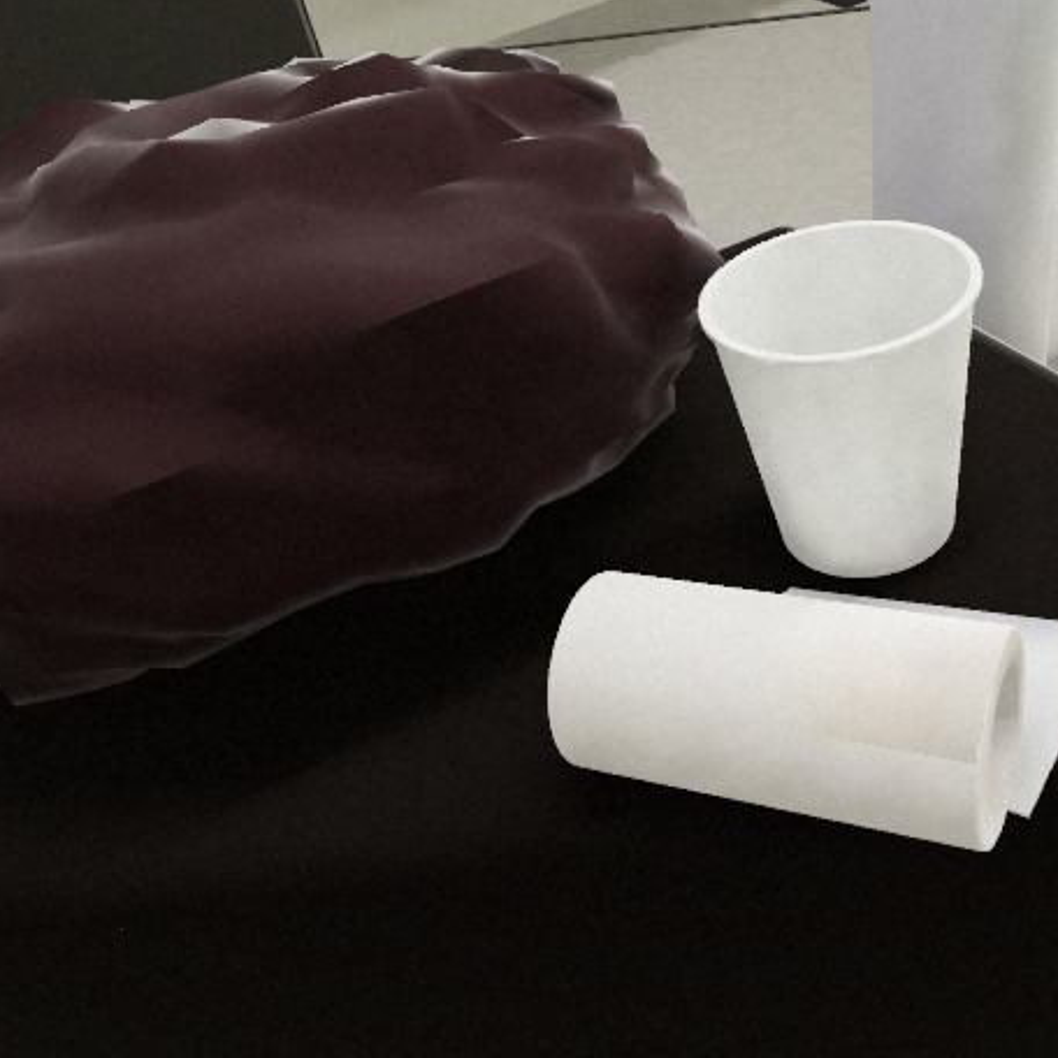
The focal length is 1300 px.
- How much is the width of the white cup at (866, 437)? [m] Number only.
= 0.061
- Determine the length of the white cup at (866, 437). [m] Number only.
= 0.102
